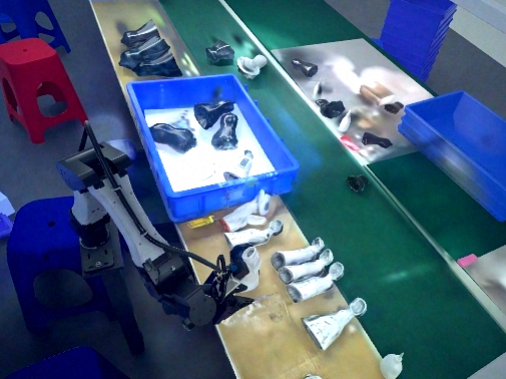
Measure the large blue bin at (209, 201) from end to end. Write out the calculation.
Physical size ≈ 43.0 cm
Edge pixels: (146, 155), (269, 119)
Size in pixels = √((269 − 146)² + (155 − 119)²) = 128 px
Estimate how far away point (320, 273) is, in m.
1.089
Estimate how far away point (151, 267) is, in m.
0.745
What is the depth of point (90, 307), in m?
1.541
